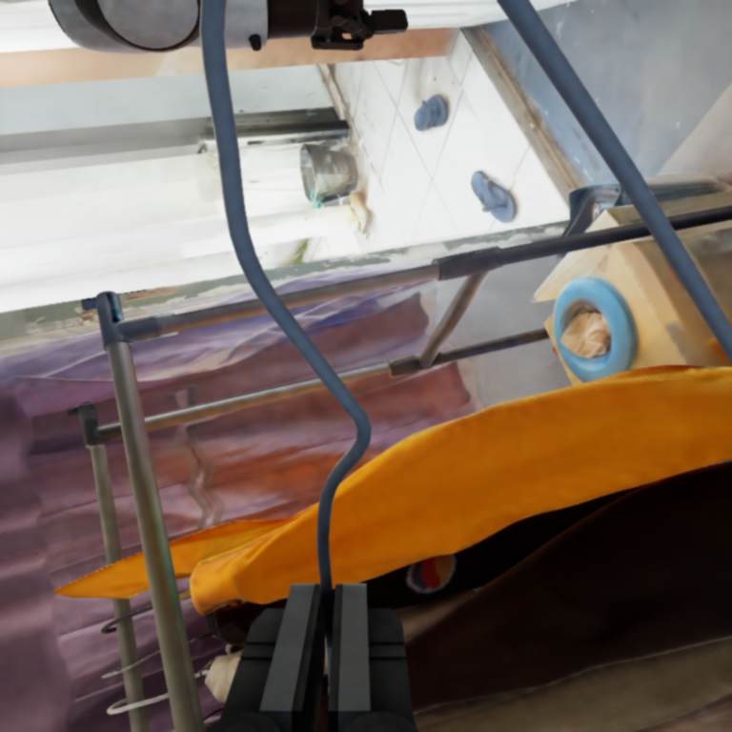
Range to the sandal at 494,203? 1734 mm.
Please tell me the depth of the orange shirt at 426,489 as seen from the camera. 489 mm.
Is the gap between the camera and the clothes rack at 184,714 smaller than 920 mm? (yes/no) Yes.
Is the distance from the camera to the crumpled paper at 586,335 smaller than the distance from the camera to the bent wire at 220,107? (yes/no) No.
Is the camera closer to the point at 708,413 than to the point at 592,259? (yes/no) Yes.
What distance is the point at 305,683 from the camera at? 94 mm.
